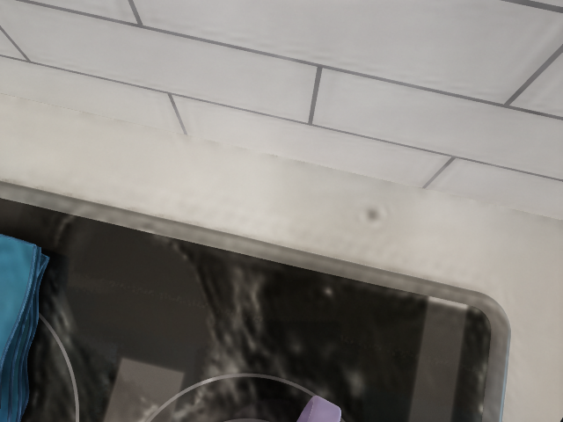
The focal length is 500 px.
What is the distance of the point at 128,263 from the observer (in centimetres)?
18.6

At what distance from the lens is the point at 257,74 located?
144 mm

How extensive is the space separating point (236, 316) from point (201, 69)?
8.7 cm

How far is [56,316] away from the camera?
0.592 ft

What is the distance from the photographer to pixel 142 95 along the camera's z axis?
176mm

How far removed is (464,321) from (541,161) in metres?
0.064

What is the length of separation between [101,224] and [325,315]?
90 millimetres

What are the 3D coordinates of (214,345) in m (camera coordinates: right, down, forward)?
(-0.024, 0.048, 0.179)

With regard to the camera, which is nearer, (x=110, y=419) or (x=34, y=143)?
(x=110, y=419)

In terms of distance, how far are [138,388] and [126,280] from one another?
38mm

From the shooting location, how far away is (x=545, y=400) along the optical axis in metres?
0.181

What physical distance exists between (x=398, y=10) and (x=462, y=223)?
11.3cm

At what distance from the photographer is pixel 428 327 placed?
0.182 m

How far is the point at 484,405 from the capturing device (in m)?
0.176

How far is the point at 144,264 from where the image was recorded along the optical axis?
0.610 feet

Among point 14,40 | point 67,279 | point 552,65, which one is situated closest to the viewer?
point 552,65

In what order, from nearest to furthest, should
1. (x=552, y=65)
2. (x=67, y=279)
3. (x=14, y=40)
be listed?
(x=552, y=65) → (x=14, y=40) → (x=67, y=279)

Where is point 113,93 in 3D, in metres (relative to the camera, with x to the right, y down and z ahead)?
(-0.061, -0.042, 0.181)

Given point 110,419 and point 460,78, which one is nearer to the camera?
point 460,78

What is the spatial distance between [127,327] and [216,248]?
43 millimetres

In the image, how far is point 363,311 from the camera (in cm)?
18.3

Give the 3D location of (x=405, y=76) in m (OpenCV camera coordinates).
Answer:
(0.032, -0.034, 0.128)
